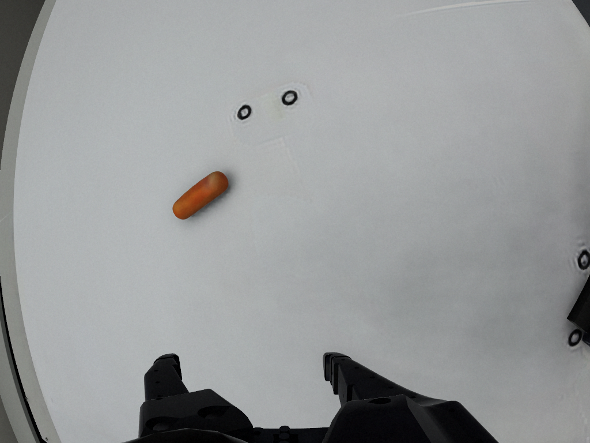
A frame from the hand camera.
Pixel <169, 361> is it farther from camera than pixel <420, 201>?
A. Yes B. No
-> B
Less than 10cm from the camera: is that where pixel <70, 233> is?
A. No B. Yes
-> A
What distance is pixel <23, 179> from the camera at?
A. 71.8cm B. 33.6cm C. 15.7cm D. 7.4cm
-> B
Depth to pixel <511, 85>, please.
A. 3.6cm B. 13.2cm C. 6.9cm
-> B
